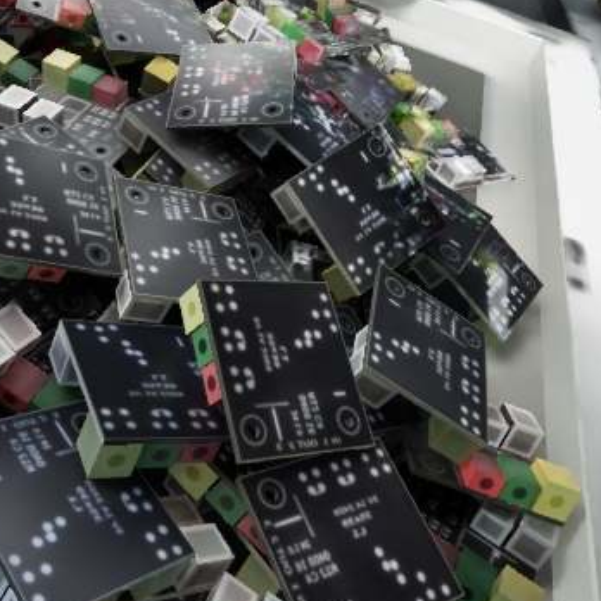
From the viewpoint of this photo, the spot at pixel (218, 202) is 21.6 centimetres away.
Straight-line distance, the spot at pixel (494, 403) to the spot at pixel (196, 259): 10.3 centimetres.
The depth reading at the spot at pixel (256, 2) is 33.7 centimetres.
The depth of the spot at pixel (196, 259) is 19.7 centimetres.
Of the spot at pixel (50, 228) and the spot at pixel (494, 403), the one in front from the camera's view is the spot at pixel (50, 228).
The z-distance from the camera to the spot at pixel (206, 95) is 22.7 centimetres.
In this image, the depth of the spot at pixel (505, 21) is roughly 45.1 centimetres.
